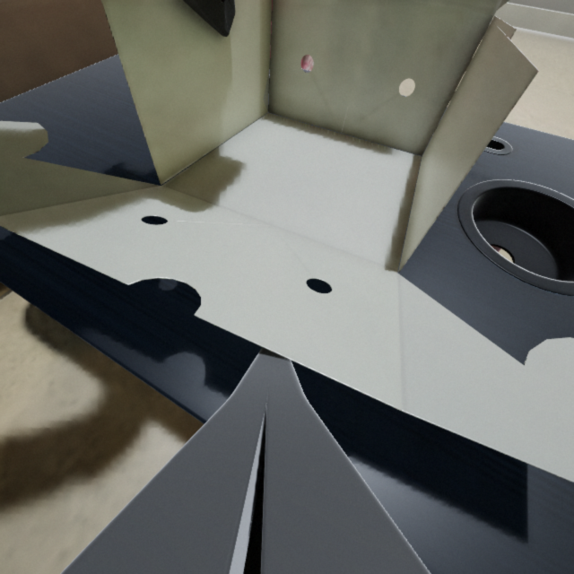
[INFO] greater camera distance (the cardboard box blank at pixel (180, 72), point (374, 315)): the cardboard box blank at pixel (180, 72)
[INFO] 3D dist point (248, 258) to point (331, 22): 0.19m
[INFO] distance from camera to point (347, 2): 0.16m
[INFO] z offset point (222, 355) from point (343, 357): 0.06m
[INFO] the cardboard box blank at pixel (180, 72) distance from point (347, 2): 0.12m
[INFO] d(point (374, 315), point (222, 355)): 0.08m
